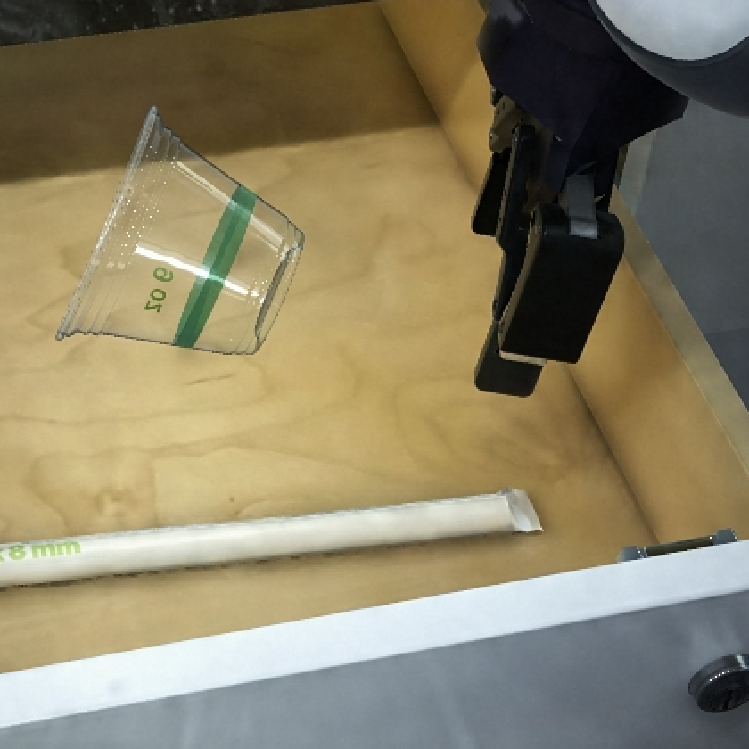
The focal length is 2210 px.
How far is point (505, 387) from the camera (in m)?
0.792
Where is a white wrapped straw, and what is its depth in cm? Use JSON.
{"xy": [193, 546], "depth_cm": 79.4}
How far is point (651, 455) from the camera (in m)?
0.814
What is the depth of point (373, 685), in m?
0.659
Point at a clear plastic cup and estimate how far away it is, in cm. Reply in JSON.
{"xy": [200, 230], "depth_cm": 83.1}
